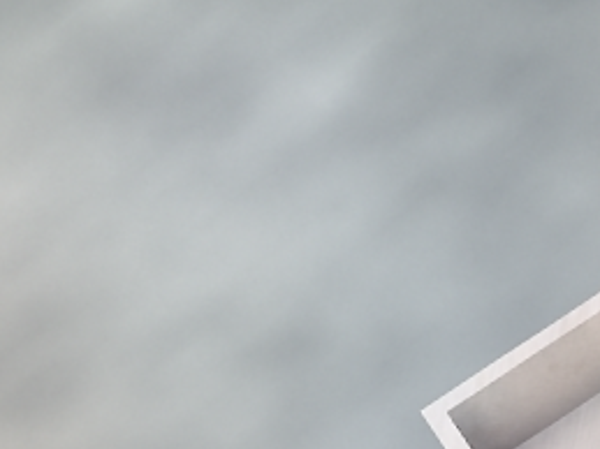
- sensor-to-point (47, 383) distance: 3.2 metres
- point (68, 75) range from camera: 3.4 metres
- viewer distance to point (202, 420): 3.2 metres
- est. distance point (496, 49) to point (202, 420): 0.2 metres
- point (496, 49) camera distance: 3.2 metres
